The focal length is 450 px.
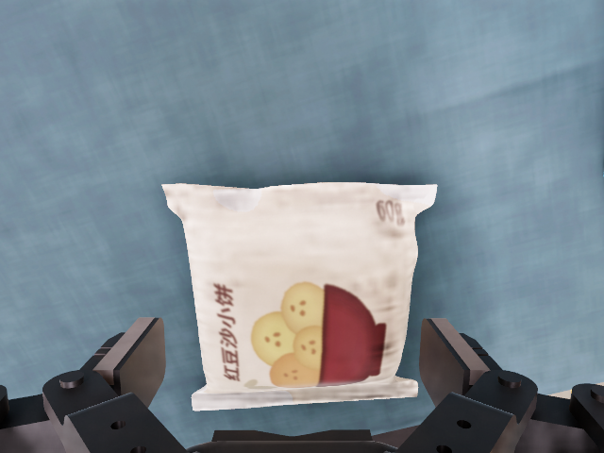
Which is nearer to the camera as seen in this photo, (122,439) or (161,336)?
(122,439)

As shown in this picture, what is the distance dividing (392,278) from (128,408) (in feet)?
0.327

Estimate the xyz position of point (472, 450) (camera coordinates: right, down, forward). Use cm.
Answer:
(2.8, 3.7, 7.4)

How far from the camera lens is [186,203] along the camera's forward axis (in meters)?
0.158

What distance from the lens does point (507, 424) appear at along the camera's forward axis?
81mm

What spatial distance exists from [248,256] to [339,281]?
33 mm

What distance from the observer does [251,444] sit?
8.4cm

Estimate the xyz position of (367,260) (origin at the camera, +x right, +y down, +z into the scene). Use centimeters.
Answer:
(2.3, 1.2, 15.5)

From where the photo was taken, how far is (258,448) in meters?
0.083

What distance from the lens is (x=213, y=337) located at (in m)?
0.169

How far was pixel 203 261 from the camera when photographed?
158 mm

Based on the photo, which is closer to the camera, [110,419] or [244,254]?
[110,419]

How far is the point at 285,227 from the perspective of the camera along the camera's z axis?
157 mm

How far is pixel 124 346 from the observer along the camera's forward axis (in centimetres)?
12.3

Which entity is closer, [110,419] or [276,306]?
[110,419]

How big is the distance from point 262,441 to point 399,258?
0.290 feet

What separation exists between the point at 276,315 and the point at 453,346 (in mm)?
63
